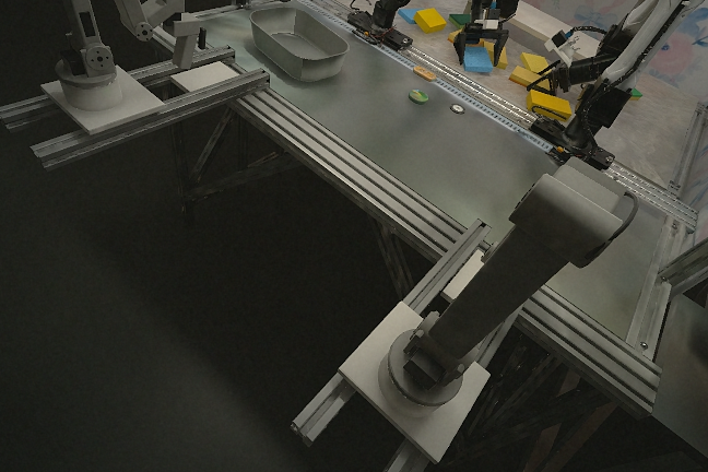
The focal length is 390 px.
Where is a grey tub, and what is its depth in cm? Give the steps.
Position in the image: (285, 39)
Edges: (253, 11), (337, 72)
Span in pixels = √((337 − 253)² + (72 − 11)²) = 104 px
True span ≈ 24.8 cm
Distance = focal length × true span ÷ span in pixels = 390 × 24.8 ÷ 104 = 93.0 cm
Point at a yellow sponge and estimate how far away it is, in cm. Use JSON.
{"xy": [425, 18], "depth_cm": 120.6}
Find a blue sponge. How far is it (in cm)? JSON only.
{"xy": [473, 60], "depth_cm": 111.5}
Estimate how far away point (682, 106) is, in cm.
127.2
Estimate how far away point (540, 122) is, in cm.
97.5
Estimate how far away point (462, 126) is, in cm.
92.1
